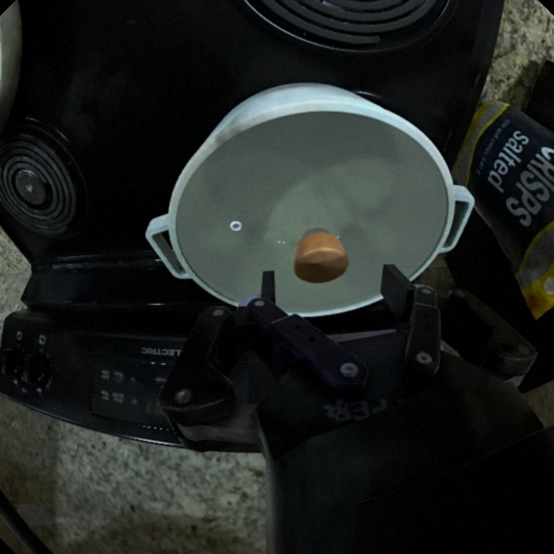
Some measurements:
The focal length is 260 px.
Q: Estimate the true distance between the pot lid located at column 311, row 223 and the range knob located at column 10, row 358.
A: The 3D distance between the pot lid located at column 311, row 223 and the range knob located at column 10, row 358 comes to 20.0in.
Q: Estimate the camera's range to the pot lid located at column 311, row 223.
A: The pot lid located at column 311, row 223 is at a depth of 7.7in.
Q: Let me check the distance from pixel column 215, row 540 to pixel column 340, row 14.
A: Going straight from pixel column 215, row 540 to pixel column 340, row 14 covers 25.1in.
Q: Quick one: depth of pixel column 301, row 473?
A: From the lens, pixel column 301, row 473 is about 1.6in away.
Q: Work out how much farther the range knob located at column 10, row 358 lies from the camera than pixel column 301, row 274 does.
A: The range offset of the range knob located at column 10, row 358 beyond pixel column 301, row 274 is 1.9in.
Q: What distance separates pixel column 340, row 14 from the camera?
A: Along the camera's viewing axis, pixel column 340, row 14 is 5.4in out.
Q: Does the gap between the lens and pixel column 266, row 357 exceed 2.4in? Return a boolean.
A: true
